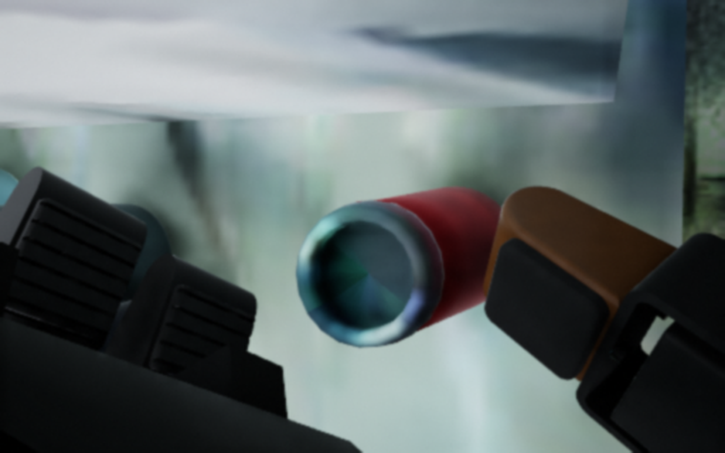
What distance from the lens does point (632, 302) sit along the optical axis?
0.091 meters

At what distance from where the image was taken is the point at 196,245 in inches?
9.85

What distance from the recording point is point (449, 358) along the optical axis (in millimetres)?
211

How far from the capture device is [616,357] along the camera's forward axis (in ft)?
0.330

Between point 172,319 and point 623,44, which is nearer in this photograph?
point 172,319

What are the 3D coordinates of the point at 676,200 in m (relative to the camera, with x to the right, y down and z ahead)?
(0.097, -0.008, 0.184)

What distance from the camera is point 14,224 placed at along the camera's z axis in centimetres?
10.5

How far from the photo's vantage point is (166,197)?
0.255m

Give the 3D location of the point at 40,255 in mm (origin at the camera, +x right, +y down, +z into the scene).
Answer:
(-56, 5, 103)

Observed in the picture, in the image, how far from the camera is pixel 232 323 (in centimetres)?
12.9

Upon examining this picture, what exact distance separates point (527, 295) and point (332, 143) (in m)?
0.134

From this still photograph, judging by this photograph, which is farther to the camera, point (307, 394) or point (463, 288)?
point (307, 394)

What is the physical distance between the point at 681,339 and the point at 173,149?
0.705 feet

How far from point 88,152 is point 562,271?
0.776 feet

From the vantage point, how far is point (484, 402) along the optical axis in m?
0.207

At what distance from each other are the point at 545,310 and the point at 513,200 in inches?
0.83

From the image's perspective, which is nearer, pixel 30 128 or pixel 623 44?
pixel 623 44
